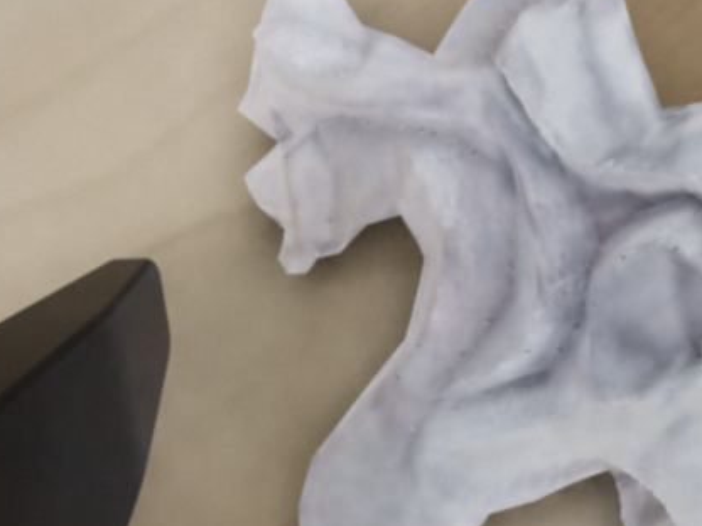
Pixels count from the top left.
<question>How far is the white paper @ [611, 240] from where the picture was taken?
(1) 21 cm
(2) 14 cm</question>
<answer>2</answer>
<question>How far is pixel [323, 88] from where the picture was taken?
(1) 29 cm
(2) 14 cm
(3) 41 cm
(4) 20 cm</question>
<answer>2</answer>
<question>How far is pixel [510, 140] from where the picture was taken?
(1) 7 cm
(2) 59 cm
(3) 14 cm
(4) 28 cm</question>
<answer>3</answer>
